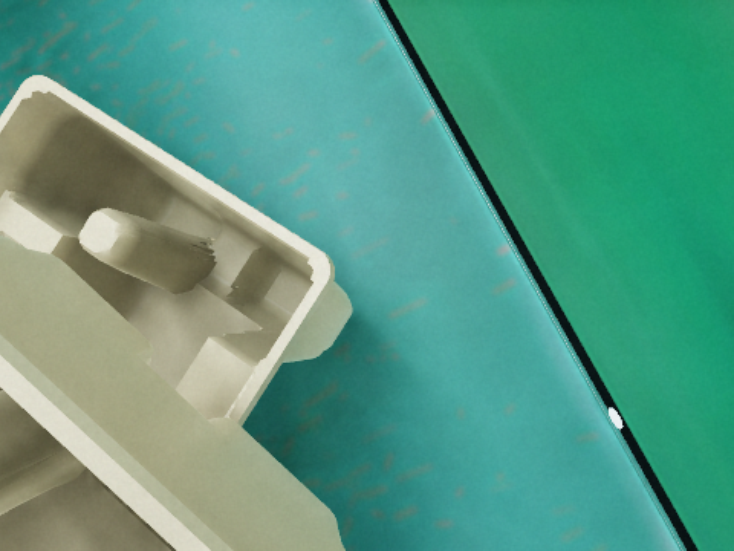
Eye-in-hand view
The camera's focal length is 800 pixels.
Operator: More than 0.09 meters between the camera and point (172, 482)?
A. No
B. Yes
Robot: B. Yes
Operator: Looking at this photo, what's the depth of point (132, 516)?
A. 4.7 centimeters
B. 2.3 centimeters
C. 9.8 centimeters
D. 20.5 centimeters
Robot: D. 20.5 centimeters
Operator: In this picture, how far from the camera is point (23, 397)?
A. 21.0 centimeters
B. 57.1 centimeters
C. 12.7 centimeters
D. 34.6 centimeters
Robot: C. 12.7 centimeters
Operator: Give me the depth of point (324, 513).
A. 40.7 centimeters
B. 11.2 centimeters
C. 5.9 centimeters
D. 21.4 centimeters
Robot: D. 21.4 centimeters
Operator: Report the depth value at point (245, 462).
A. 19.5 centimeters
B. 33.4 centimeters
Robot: A. 19.5 centimeters
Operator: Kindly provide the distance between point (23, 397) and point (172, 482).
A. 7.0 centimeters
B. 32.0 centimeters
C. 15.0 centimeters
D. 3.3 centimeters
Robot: D. 3.3 centimeters
